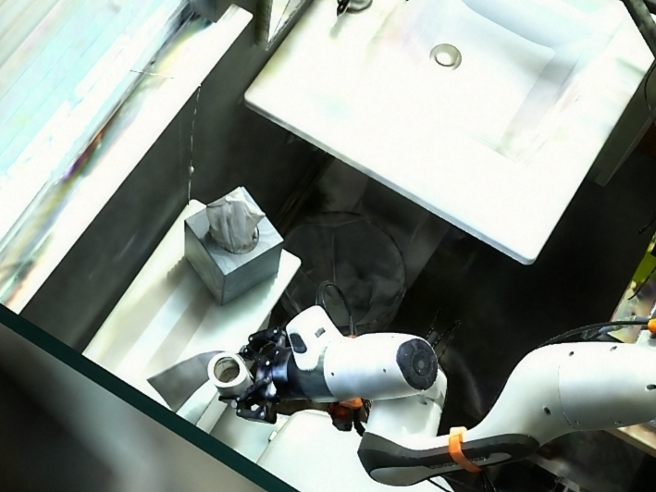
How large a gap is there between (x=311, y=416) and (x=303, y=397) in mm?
612

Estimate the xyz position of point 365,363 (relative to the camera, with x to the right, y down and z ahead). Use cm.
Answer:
(4.8, 15.4, 164.1)

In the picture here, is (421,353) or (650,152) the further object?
(650,152)

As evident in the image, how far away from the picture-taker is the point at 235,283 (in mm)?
1964

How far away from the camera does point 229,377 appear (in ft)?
6.259

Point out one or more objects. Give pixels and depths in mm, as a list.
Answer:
- tissue box [222,275]: 1911 mm
- toilet paper roll [227,364]: 1848 mm

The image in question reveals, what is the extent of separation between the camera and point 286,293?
263.2 cm

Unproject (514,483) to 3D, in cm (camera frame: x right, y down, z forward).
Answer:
(38.8, 49.3, 260.9)

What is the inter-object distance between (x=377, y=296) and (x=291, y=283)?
186 mm

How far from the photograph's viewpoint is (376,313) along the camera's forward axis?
2659 millimetres

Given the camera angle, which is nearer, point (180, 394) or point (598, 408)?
point (598, 408)

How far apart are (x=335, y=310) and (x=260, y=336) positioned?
93.0 centimetres

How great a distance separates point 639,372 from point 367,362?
1.137ft

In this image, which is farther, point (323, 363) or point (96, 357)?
point (96, 357)

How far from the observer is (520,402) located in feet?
5.137

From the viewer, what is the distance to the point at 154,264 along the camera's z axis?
6.690 ft

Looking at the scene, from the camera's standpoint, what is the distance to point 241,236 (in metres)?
1.911

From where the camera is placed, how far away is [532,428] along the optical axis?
156.5 centimetres
